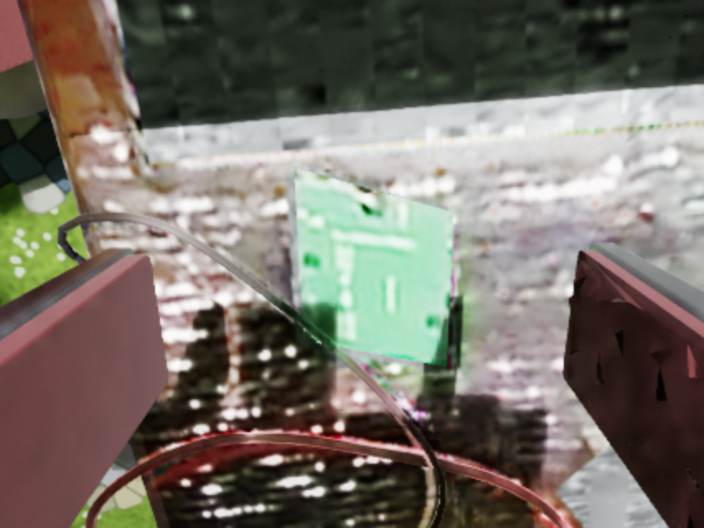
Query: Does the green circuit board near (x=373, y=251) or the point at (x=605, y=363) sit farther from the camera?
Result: The green circuit board near (x=373, y=251).
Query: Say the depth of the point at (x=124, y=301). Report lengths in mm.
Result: 66 mm.
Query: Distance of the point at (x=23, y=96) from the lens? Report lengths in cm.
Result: 61.6 cm.
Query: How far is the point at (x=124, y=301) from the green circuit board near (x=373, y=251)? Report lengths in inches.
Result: 3.1 in.
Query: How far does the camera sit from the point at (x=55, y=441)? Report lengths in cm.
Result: 5.1 cm.
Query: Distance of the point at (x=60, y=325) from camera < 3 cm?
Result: No.
